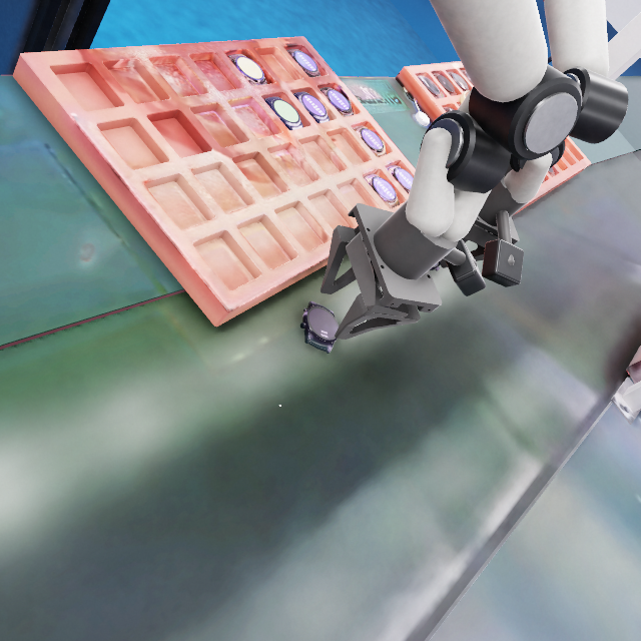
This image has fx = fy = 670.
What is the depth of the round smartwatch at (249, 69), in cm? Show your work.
True span ≈ 5.0 cm
Edges: (237, 54), (263, 85)
Span in the image = √((263 - 237)² + (85 - 54)²) = 40 px
Distance = focal length · true span / span in the image = 670 · 5.0 / 40 = 83.8 cm
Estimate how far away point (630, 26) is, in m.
0.83
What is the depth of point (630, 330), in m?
1.13
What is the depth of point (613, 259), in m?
1.26
